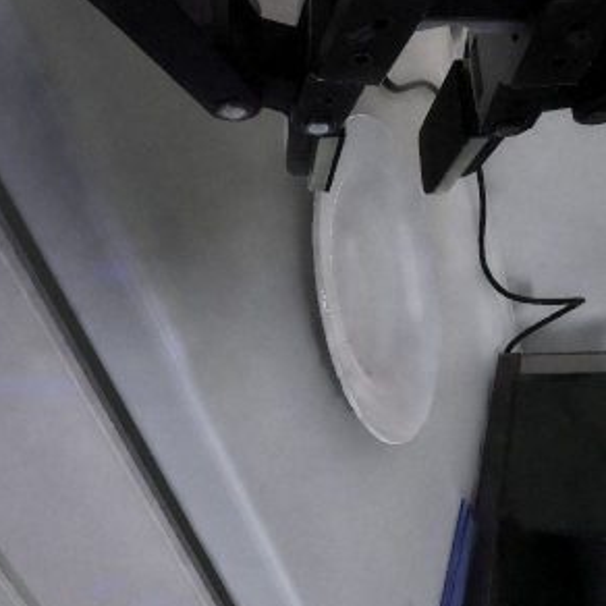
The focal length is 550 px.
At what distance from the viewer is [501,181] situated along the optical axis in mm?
683

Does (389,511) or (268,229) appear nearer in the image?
(268,229)

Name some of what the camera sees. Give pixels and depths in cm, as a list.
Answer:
- white plate (378,252): 34.9 cm

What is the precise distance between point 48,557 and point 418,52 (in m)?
0.486

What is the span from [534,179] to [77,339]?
549mm

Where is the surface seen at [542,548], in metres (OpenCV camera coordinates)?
(0.191, 0.194, 0.465)

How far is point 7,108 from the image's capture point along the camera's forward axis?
0.525ft

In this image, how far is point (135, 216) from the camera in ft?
0.577

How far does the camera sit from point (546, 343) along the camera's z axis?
0.780m

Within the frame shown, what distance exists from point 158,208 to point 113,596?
245mm

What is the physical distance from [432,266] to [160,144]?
258 mm

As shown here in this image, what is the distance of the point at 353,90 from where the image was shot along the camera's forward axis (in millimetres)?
105

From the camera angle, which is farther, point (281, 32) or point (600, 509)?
point (600, 509)

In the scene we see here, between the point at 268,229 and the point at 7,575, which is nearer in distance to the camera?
the point at 268,229

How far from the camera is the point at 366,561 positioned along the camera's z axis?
30.3cm

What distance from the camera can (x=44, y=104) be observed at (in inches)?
6.06

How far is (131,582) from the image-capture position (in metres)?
0.302

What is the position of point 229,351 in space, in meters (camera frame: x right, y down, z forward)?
(-0.028, 0.018, 0.214)
